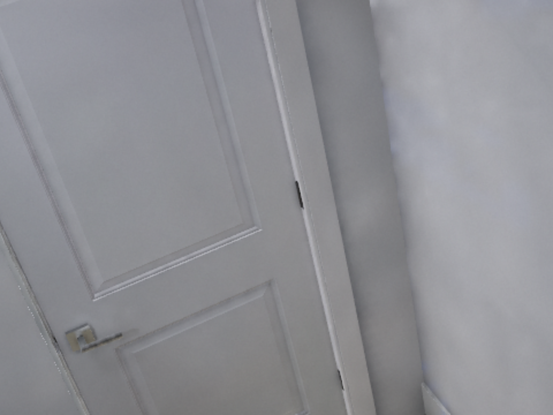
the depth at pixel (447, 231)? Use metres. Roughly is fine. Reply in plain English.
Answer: I'd say 2.4 meters.
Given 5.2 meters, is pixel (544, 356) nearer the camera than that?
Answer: Yes
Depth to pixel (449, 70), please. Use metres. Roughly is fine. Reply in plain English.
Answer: About 2.0 meters from the camera.
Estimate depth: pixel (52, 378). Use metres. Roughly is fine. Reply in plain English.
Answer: Roughly 2.5 meters from the viewpoint.
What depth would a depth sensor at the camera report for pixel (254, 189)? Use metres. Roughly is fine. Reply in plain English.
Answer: It's roughly 2.5 meters from the lens.
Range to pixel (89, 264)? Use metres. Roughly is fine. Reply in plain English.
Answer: Roughly 2.4 meters from the viewpoint.
